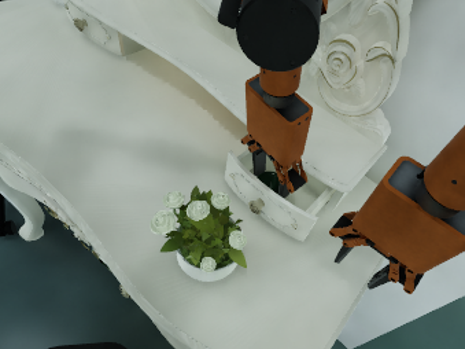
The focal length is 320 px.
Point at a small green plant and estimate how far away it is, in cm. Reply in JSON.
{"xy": [210, 227], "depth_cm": 38.6}
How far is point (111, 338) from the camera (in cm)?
106.2
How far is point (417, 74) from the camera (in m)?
0.522
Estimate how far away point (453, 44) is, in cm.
46.7
